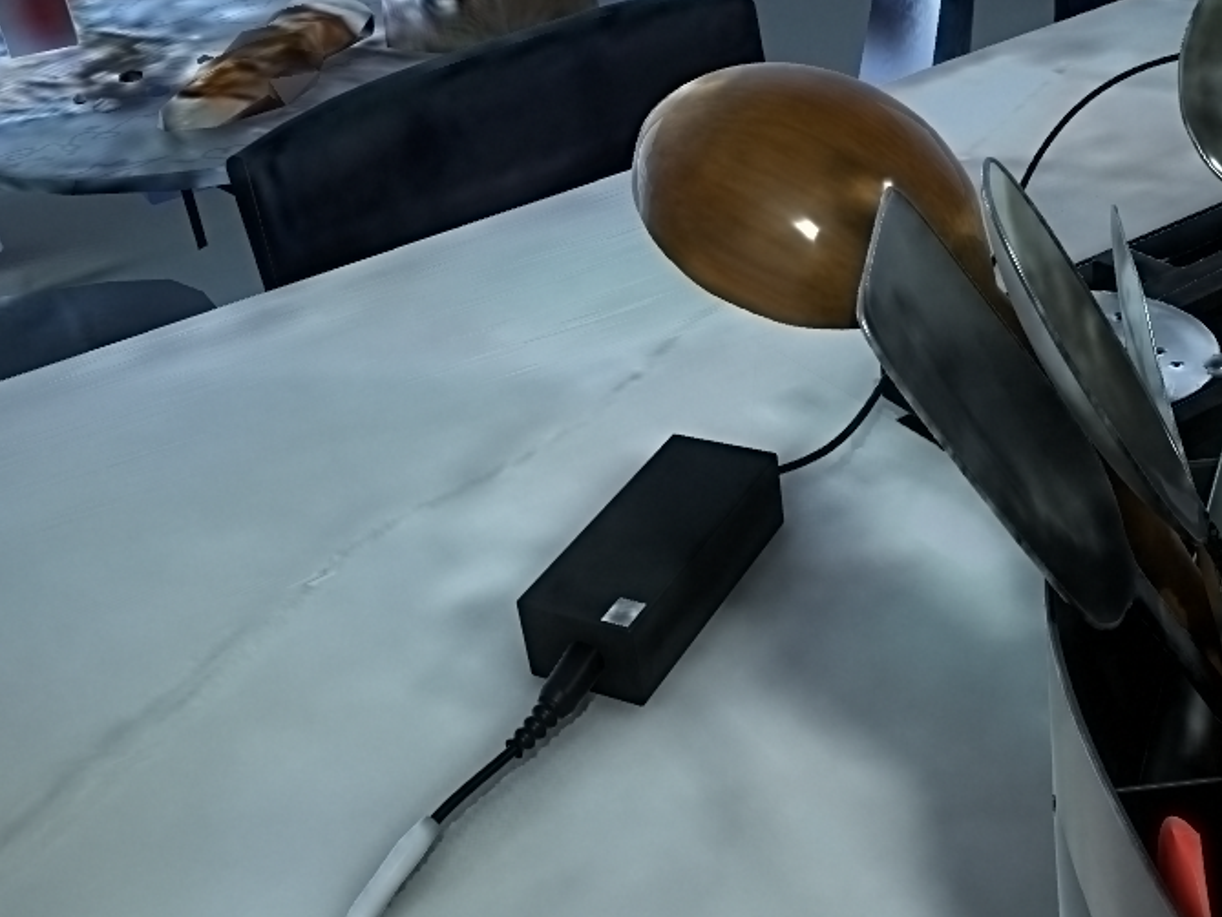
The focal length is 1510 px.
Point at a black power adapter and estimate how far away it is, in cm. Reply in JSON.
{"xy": [632, 559], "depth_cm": 50.9}
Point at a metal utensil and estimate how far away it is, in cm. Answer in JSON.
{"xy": [1047, 273], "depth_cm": 28.8}
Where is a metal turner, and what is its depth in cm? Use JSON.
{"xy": [1095, 565], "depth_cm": 27.4}
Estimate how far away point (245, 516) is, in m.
0.623
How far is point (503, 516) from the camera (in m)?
0.600
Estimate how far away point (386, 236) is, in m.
1.020
